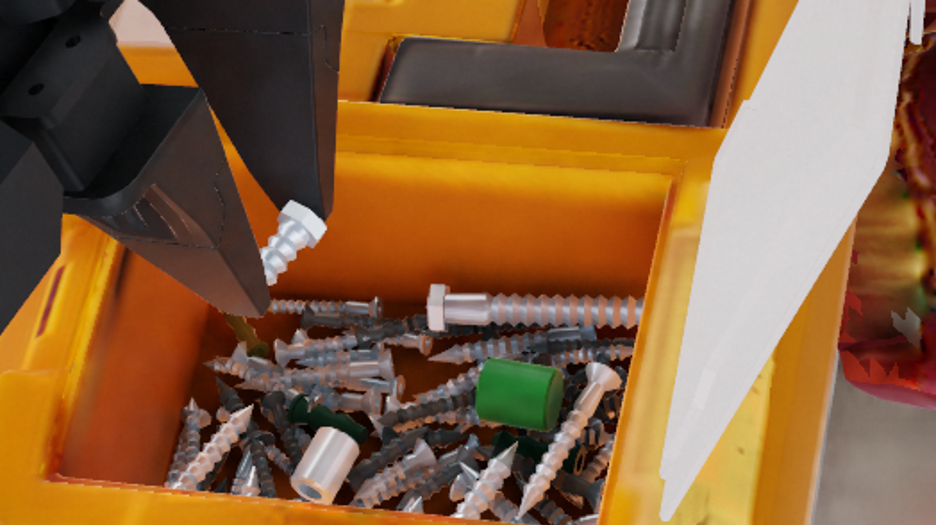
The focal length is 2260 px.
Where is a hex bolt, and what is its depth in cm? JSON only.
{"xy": [452, 304], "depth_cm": 53.6}
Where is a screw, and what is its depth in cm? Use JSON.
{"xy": [488, 486], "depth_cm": 50.8}
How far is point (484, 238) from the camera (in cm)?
53.5
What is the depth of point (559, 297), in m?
0.534
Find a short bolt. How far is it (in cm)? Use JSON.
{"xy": [281, 247], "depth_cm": 46.8}
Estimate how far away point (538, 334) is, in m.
0.539
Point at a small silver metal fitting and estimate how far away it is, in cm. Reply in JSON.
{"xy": [325, 463], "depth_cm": 51.6}
